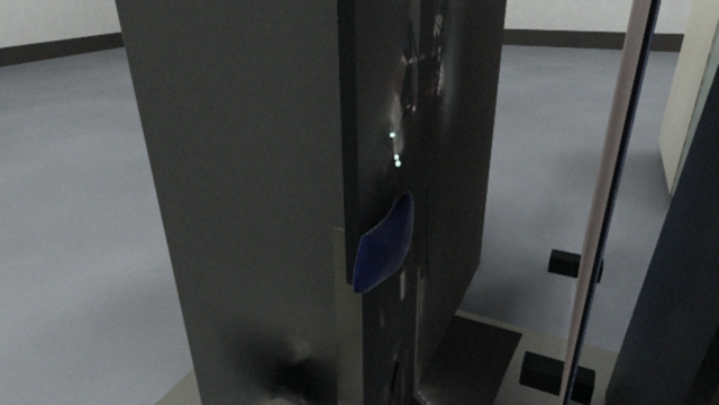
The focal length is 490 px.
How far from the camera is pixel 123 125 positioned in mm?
1605

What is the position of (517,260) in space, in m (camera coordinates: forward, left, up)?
(0.822, -0.266, -0.097)

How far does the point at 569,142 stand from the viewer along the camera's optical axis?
1369mm

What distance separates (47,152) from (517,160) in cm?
128.5

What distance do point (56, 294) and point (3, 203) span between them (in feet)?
1.507

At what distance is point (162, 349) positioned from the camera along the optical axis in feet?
2.108

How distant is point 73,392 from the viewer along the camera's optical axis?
0.579m

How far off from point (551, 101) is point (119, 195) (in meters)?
1.459

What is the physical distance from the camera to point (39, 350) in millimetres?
645

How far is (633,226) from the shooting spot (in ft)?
3.021

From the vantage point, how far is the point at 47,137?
1496mm

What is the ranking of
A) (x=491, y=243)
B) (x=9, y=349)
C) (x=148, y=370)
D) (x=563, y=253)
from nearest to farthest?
(x=148, y=370) → (x=9, y=349) → (x=563, y=253) → (x=491, y=243)

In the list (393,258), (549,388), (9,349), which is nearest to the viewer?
(393,258)

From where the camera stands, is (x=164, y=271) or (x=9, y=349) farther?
(x=164, y=271)

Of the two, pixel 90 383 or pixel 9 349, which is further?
pixel 9 349

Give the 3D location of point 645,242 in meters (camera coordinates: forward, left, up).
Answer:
(0.868, -0.508, -0.071)

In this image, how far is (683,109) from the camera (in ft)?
3.214

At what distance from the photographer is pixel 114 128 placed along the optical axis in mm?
1571

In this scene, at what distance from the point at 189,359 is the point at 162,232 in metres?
0.377

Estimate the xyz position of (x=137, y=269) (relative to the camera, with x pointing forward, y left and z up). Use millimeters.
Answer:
(818, 372, -112)

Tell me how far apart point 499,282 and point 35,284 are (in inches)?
29.12

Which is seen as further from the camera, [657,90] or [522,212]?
[657,90]

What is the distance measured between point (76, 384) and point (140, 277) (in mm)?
229
